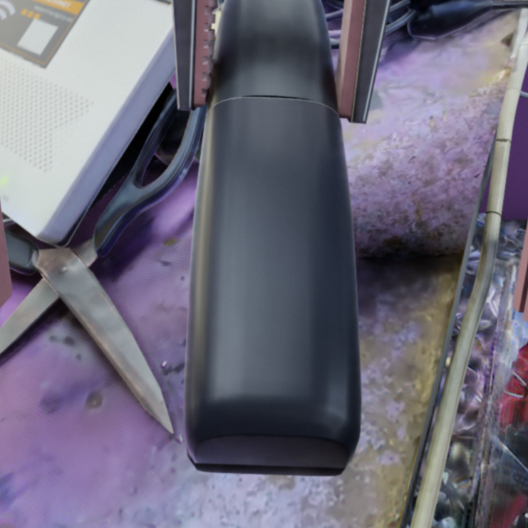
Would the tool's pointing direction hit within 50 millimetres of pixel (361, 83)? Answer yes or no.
Yes.
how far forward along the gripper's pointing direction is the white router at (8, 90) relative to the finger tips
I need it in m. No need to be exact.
0.26 metres.
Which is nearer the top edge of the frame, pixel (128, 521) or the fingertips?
The fingertips.
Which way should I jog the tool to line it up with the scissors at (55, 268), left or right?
Left.
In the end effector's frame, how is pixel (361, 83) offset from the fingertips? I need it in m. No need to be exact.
Right by 0.03 metres, up by 0.02 metres, forward by 0.06 metres.
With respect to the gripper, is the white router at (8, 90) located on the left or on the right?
Left.
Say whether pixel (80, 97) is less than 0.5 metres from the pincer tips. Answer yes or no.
Yes.
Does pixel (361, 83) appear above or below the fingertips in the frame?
Above.
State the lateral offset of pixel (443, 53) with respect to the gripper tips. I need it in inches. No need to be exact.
Right by 4 inches.
